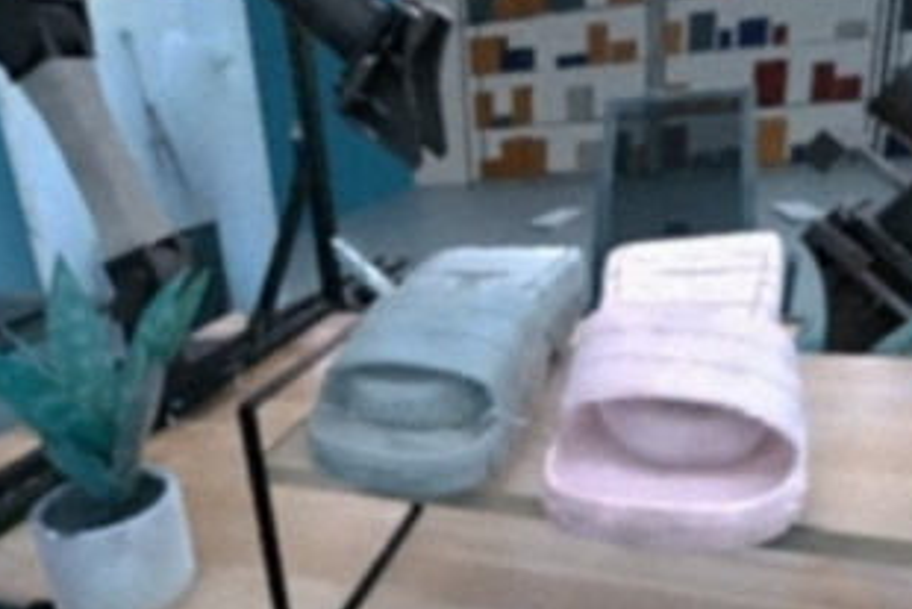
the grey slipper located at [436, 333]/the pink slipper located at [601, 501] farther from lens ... the grey slipper
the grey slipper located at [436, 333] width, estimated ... 10.0 cm
